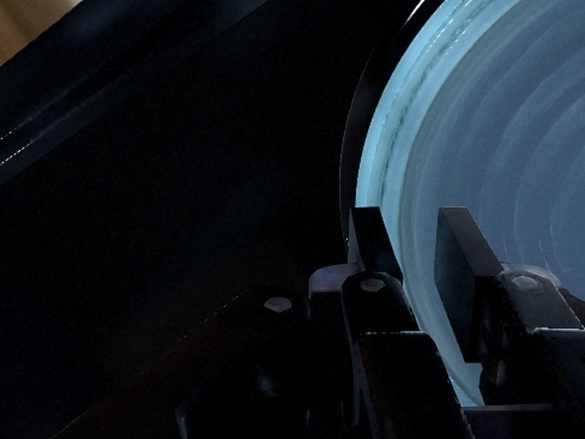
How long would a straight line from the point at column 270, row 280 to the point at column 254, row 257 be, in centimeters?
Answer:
1.2 centimeters
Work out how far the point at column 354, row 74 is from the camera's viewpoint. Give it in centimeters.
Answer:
23.4 centimeters
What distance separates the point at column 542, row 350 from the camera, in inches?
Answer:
4.0 inches
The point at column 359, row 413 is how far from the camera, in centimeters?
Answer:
10.5 centimeters
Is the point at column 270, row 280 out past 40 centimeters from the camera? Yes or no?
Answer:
No
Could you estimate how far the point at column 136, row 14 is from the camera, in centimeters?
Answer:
23.7 centimeters
